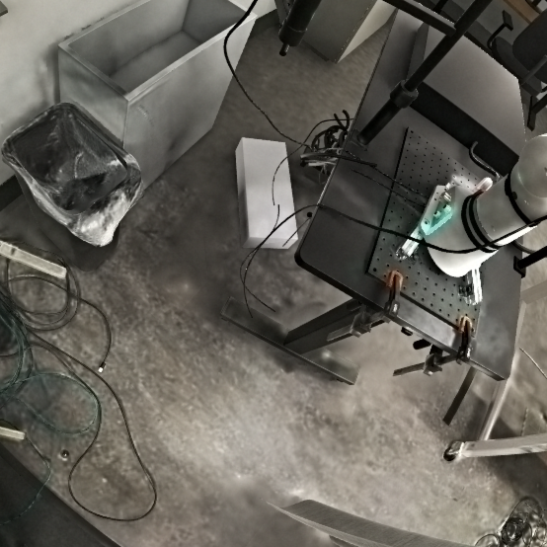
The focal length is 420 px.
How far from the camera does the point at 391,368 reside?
1.736 meters

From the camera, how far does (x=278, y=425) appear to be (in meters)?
1.487

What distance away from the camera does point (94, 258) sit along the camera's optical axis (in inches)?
51.42

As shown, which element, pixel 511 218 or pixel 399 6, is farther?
pixel 511 218

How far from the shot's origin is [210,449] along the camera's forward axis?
1371 mm

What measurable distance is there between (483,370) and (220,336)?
3.087 ft

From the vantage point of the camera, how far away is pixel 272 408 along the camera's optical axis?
59.03 inches

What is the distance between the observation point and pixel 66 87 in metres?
1.036

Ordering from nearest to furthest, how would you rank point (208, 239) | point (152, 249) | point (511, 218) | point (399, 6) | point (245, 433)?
point (399, 6) → point (511, 218) → point (245, 433) → point (152, 249) → point (208, 239)

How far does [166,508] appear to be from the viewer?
1.246 m

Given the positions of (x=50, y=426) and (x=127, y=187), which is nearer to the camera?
(x=127, y=187)

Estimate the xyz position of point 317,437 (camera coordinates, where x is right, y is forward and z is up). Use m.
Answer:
(0.175, 1.522, -0.637)

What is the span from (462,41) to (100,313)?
158.7 centimetres

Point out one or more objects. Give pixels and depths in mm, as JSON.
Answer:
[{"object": "waste bin", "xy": [76, 175], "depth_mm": 1129}]

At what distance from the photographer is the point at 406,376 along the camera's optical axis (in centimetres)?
175.0

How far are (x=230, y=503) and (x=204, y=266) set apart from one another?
0.897m

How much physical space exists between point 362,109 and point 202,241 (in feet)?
2.846

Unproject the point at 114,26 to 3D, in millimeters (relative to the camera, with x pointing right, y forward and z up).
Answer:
(-482, 1032, 741)
